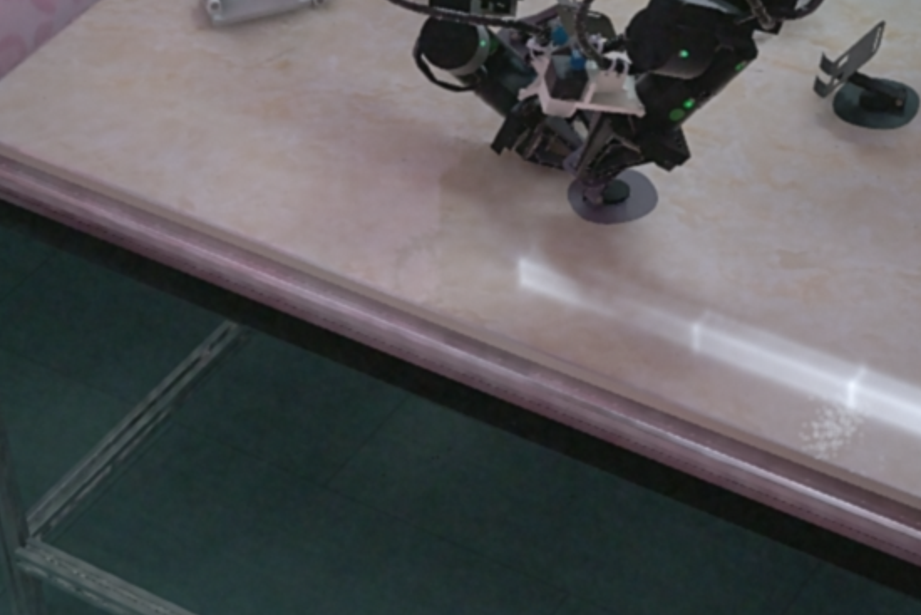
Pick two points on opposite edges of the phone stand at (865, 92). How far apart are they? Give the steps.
Actual size ≈ 8.9 cm
Endpoints: (846, 50), (882, 129)
Size in pixels = √((882 − 846)² + (129 − 50)²) = 87 px
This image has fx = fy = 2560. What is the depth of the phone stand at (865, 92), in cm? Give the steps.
Distance = focal length × actual size / size in pixels = 2560 × 8.9 / 87 = 261.9 cm
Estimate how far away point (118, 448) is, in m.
3.10
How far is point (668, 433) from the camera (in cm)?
222.4
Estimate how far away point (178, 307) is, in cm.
352.7
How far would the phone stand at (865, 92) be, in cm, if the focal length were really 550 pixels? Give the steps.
Distance = focal length × actual size / size in pixels = 550 × 8.9 / 87 = 56.3 cm
